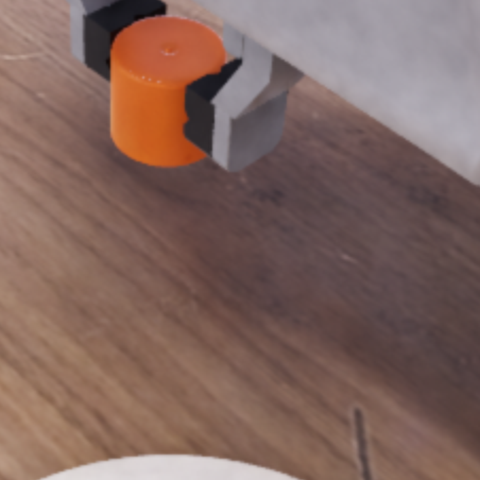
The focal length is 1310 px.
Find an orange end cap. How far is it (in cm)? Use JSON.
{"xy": [147, 132], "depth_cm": 29.8}
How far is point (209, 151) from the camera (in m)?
0.29
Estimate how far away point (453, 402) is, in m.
0.30
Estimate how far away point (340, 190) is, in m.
0.35
